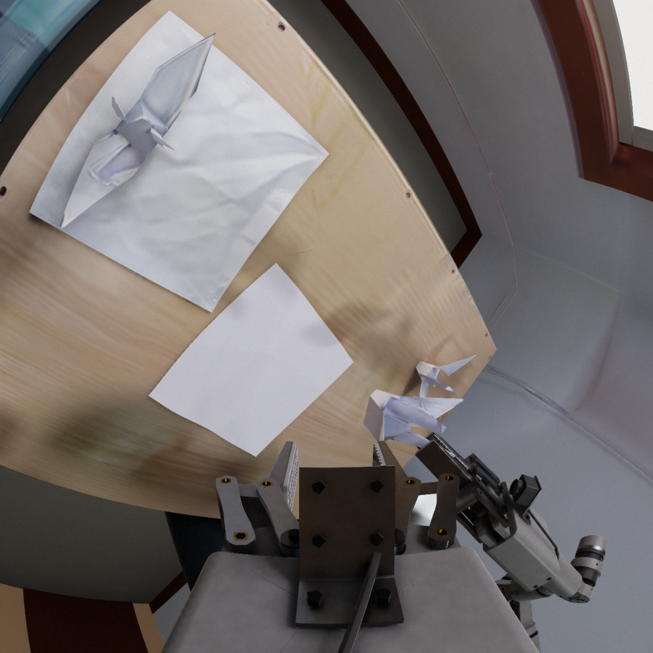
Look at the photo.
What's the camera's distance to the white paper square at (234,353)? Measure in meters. roughly 0.369 m
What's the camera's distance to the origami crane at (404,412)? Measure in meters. roughly 0.285 m
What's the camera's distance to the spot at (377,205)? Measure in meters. roughly 0.383 m
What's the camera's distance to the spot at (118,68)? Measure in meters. roughly 0.177 m
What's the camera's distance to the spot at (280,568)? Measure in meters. roughly 0.083 m
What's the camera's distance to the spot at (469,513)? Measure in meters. roughly 0.265 m
